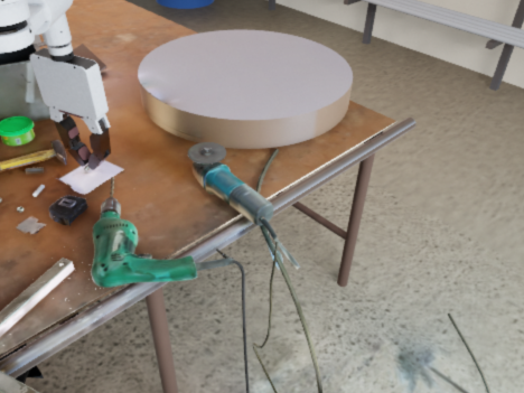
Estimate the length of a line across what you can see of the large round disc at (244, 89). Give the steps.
Real size ≈ 63.4 cm
Edges: (139, 89), (351, 89)
Size in the image = 351 − 139 = 212 px
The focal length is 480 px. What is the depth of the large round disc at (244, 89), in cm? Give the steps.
Distance = focal length × real size / size in the image = 480 × 63.4 / 212 = 143.5 cm
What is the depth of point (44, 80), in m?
1.046
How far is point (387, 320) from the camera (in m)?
1.790
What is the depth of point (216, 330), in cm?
172.4
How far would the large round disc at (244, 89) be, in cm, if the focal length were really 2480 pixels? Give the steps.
Distance = focal length × real size / size in the image = 2480 × 63.4 / 212 = 741.7 cm
